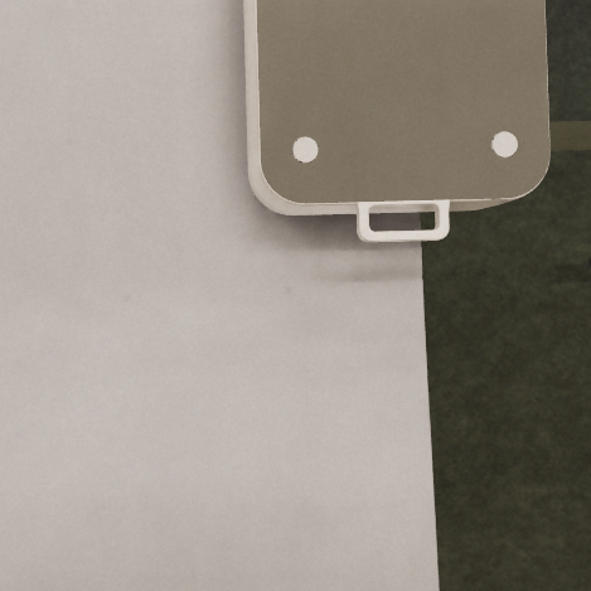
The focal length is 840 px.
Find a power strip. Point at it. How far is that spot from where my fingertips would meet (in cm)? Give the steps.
Where the fingertips would meet: at (156, 377), depth ≈ 8.7 cm
Power strip: at (450, 47), depth ≈ 19.9 cm
Forward = object depth - fingertip depth = 19.9 - 8.7 = 11.2 cm
Right of the fingertips ≈ 6.4 cm
Down from the fingertips ≈ -6.6 cm
Total distance = √(forward² + right² + down²) = √(11.2² + 6.4² + (-6.6)²) = 14.5 cm
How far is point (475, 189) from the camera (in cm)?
19.8
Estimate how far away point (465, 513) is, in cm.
85.9
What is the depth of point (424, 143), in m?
0.20
